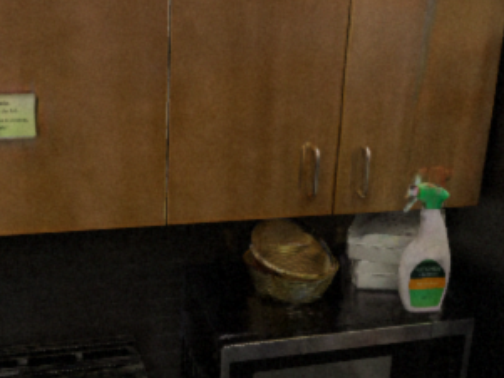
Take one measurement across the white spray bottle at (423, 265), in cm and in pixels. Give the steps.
Actual size ≈ 27.4 cm
Opposite edges: (419, 312), (432, 184)
Size in pixels = √((432 − 419)² + (312 − 184)²) = 129 px
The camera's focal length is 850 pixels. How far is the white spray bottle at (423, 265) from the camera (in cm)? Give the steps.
Distance = focal length × actual size ÷ size in pixels = 850 × 27.4 ÷ 129 = 180.5 cm
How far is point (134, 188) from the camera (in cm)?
158.2
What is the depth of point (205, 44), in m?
1.535
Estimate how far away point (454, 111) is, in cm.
175.0
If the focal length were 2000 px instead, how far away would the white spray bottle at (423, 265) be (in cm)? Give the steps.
Distance = focal length × actual size ÷ size in pixels = 2000 × 27.4 ÷ 129 = 424.8 cm
